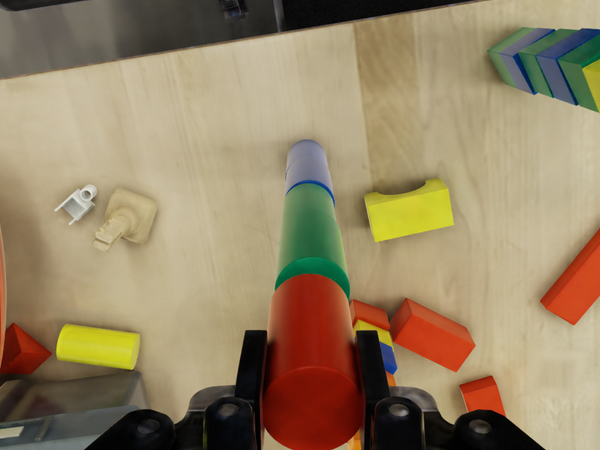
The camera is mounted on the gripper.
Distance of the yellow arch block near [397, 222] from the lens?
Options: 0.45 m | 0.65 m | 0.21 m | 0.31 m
0.45 m
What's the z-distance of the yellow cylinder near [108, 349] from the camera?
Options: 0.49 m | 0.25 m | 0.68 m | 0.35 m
0.49 m
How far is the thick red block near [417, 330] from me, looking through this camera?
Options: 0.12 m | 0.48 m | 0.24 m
0.48 m
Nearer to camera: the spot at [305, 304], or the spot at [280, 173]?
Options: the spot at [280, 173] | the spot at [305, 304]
the spot at [305, 304]
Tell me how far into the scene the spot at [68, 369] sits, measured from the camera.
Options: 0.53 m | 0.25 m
0.53 m
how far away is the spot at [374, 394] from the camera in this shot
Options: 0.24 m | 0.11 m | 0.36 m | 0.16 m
0.16 m
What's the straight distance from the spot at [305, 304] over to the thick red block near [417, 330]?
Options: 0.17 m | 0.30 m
0.30 m
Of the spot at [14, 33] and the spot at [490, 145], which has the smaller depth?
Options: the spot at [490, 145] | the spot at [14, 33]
the spot at [490, 145]
